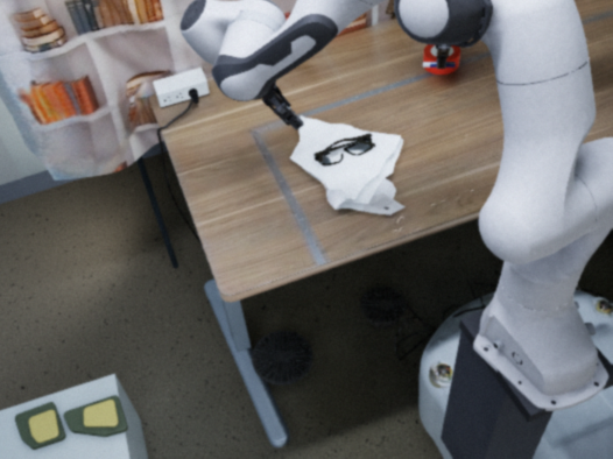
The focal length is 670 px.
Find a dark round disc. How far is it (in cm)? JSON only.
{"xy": [284, 348], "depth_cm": 216.5}
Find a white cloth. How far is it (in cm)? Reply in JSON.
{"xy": [356, 186], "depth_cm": 146.9}
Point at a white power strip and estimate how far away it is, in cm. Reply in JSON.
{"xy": [171, 93], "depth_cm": 175.6}
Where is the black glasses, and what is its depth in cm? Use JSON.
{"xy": [361, 143], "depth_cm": 156.4}
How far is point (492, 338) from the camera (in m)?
1.155
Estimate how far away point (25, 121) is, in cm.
172.8
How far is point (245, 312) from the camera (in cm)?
235.2
